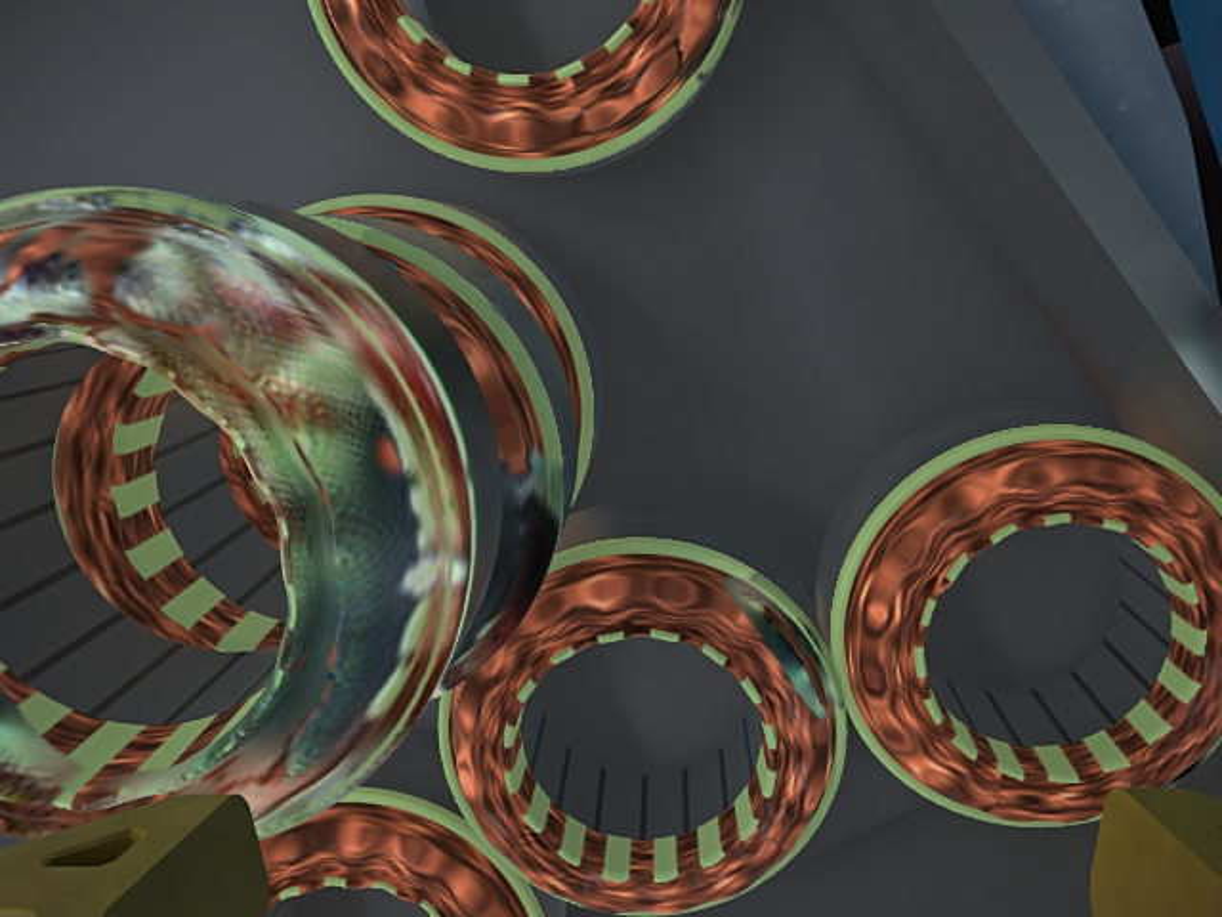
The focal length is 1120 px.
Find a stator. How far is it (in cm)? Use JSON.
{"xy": [382, 44], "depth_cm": 26.9}
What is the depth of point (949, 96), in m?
0.266
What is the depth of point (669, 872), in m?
0.304
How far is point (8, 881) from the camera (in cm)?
7.8
